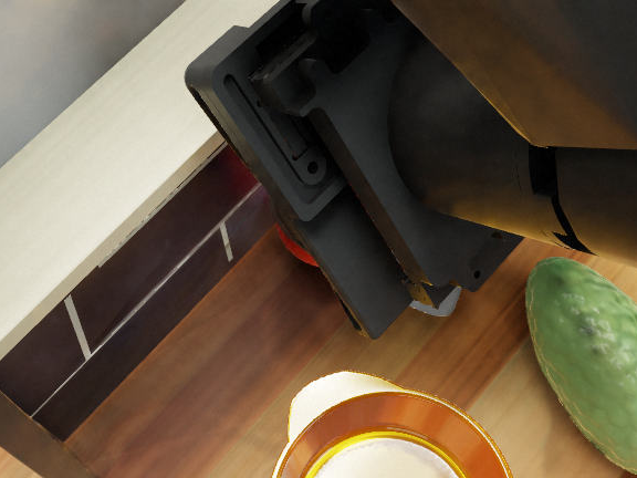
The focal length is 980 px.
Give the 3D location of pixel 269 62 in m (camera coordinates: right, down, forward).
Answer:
(-0.012, -0.044, 0.241)

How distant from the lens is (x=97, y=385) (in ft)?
1.185

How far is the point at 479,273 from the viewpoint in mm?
287

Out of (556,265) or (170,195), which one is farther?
(556,265)

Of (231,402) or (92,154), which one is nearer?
(92,154)

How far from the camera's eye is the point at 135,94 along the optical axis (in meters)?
0.299

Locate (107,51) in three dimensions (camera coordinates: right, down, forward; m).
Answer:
(-0.064, -0.057, 0.296)

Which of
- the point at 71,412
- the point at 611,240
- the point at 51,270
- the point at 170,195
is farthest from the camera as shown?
the point at 71,412

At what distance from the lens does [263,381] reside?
1.247 ft

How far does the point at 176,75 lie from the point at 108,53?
0.021m

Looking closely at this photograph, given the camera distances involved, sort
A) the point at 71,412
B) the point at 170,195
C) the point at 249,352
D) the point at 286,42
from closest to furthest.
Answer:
the point at 286,42 < the point at 170,195 < the point at 71,412 < the point at 249,352

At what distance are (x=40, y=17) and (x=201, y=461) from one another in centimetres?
18.2

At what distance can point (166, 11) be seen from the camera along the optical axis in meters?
0.308

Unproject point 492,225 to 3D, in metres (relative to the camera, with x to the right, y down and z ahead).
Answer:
(0.043, -0.003, 0.242)

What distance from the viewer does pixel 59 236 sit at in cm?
28.1

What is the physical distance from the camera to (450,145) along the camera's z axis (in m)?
0.230

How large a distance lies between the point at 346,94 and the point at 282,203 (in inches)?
1.48

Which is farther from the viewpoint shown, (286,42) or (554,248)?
(554,248)

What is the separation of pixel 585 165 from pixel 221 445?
0.712 ft

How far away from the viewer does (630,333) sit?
13.46 inches

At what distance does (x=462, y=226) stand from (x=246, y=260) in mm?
147

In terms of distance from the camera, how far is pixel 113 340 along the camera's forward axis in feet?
1.129

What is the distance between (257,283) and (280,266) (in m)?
0.012
